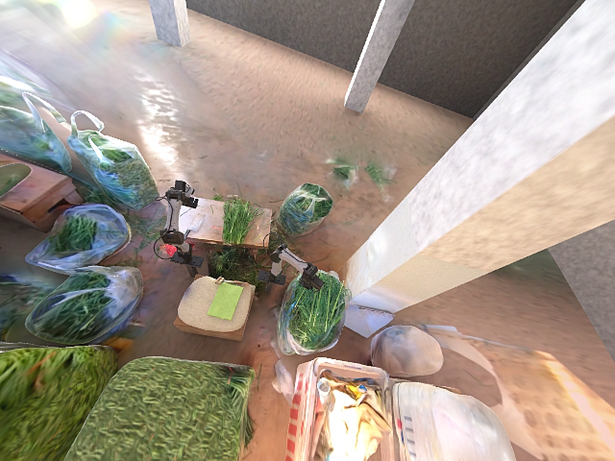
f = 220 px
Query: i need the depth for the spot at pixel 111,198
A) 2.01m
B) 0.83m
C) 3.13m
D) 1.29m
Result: A
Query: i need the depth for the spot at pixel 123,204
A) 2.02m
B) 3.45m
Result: A
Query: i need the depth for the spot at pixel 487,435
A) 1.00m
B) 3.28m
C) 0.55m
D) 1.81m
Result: A
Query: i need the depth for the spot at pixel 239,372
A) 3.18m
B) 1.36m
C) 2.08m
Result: B
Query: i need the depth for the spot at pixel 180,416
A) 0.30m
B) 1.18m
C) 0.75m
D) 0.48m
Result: B
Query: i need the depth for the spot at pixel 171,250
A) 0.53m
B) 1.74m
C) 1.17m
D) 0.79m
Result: B
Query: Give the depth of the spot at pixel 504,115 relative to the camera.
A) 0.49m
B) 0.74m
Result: B
